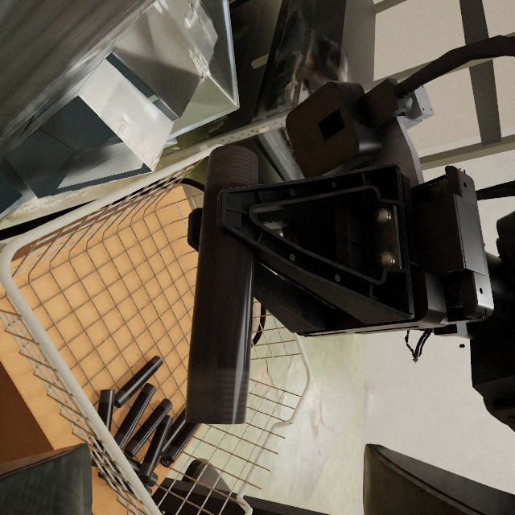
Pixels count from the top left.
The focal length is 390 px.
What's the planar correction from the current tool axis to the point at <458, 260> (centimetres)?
8.2 cm right, 3.2 cm up
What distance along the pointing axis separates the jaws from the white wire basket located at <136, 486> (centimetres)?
33.1 cm
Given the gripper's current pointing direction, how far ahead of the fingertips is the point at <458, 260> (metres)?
0.082 m
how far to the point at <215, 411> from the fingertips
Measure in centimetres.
5.1 cm
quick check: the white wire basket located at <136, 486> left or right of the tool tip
left
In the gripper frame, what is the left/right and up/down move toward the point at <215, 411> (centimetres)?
0.6 cm left, 1.1 cm down
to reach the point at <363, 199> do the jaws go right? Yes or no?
yes
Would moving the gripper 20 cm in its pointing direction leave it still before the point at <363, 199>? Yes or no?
no
